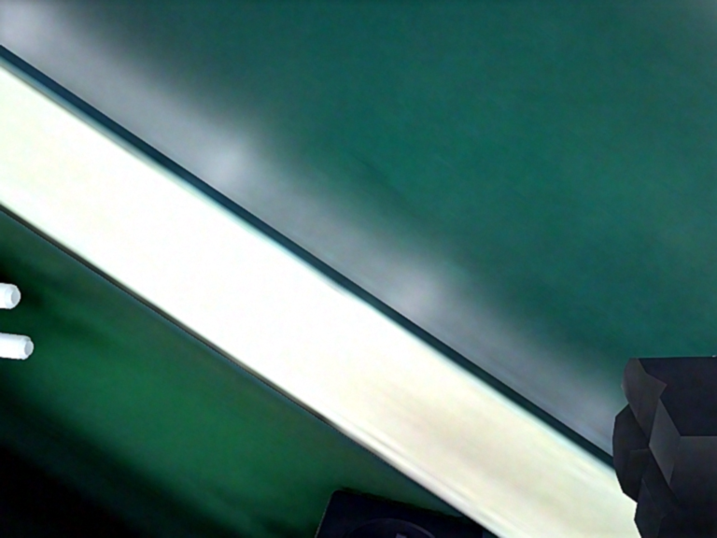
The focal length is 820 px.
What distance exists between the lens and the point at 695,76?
211mm

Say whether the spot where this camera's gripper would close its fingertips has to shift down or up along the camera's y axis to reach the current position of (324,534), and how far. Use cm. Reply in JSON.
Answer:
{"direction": "down", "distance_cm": 7.5}

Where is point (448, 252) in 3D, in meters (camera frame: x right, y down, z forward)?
(0.027, -0.005, 0.250)

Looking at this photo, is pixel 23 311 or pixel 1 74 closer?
pixel 1 74

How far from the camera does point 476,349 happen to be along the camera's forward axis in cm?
26.4

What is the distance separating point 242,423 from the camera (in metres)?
0.30

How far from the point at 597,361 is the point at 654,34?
0.10 meters

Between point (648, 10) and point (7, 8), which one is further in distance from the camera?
point (7, 8)

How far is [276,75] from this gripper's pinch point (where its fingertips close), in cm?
15.3

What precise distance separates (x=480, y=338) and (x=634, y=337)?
0.05m

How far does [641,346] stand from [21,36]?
21.0 centimetres

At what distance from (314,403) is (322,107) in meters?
0.10

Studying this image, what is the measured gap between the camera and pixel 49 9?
0.24 meters

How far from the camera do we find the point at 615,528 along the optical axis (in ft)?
0.90

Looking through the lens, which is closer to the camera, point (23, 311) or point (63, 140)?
point (63, 140)

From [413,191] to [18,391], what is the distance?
7.10 inches

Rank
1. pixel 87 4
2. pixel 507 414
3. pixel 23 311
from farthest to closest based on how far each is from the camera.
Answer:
pixel 23 311
pixel 507 414
pixel 87 4

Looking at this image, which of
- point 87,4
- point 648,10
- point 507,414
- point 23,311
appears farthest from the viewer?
point 23,311

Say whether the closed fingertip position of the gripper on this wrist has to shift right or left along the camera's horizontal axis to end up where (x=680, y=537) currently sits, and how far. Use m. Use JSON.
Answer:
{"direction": "right", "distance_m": 0.042}

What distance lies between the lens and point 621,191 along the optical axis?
0.23 m

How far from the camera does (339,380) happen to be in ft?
0.90

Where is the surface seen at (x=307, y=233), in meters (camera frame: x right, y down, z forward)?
(-0.016, -0.011, 0.258)

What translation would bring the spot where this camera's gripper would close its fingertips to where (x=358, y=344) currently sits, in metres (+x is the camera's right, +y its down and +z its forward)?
(0.007, 0.008, 0.162)

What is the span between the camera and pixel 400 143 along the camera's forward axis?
237 mm

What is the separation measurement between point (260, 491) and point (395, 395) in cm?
7.8

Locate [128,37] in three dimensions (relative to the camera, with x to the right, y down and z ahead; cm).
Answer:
(-6.8, -6.8, 24.2)

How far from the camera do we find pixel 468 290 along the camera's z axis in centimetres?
25.4
